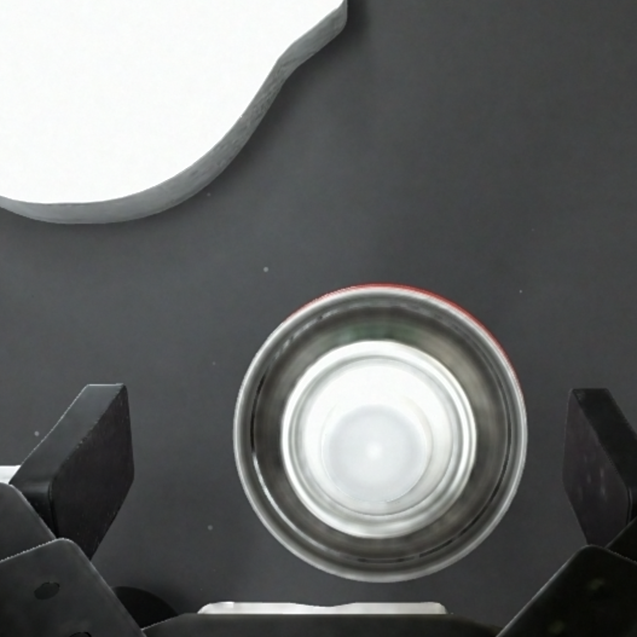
Q: Given the gripper's current pointing direction, how far ahead of the fingertips is the surface at (369, 40)?
A: around 150mm
Q: Looking at the image, how far left or right of the fingertips is the surface at (369, 40)?
A: right: 4mm
Q: Camera frame question: should the TCP go up or down to point at the surface at (369, 40)?
A: up
